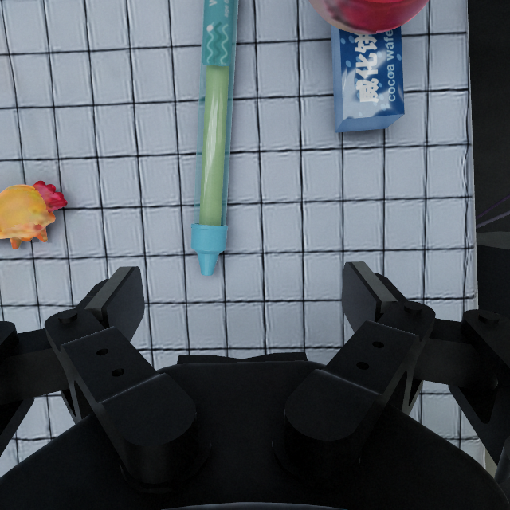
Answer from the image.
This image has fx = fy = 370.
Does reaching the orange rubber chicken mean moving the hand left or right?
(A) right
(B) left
B
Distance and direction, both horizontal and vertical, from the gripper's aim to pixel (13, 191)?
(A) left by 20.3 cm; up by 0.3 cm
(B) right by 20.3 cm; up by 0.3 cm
A
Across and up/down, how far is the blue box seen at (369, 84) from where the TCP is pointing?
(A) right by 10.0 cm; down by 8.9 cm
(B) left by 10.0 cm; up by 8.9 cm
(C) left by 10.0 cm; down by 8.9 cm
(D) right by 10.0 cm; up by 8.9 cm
D
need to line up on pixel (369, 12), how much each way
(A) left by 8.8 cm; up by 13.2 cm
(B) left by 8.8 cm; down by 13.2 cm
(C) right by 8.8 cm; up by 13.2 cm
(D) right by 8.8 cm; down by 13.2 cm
C
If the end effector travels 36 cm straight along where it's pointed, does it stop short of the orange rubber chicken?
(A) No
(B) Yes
A
